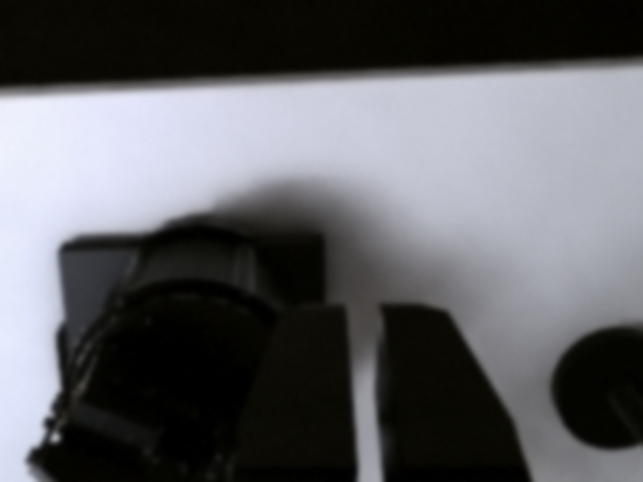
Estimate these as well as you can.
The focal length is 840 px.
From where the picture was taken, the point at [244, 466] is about 114 mm away.
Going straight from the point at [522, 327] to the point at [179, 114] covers 217 mm.
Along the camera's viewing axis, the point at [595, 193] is 437 mm out.
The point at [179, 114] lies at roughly 408 mm from the camera.
